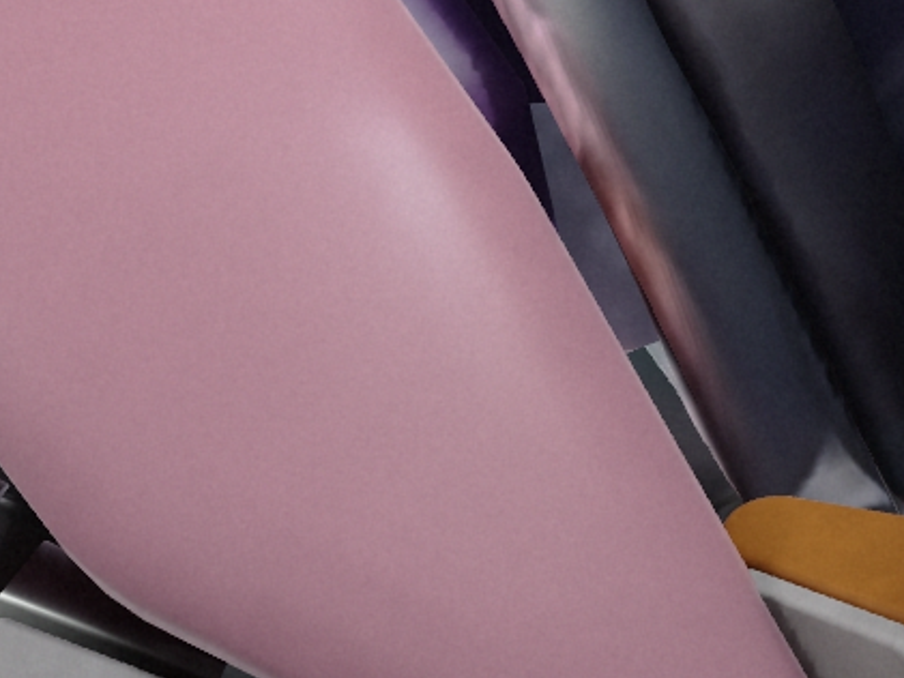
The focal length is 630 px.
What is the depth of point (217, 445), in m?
0.064
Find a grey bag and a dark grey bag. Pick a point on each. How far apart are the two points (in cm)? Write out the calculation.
Grey bag: at (688, 247), depth: about 15.7 cm
Dark grey bag: at (744, 69), depth: about 15.5 cm
Gap across the image: about 4.6 cm
Depth gap = 15.7 - 15.5 = 0.2 cm
Distance = sqrt(gap across the image^2 + depth gap^2) = sqrt(4.6^2 + 0.2^2) = 4.6 cm
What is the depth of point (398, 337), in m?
0.071
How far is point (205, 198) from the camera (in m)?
0.071
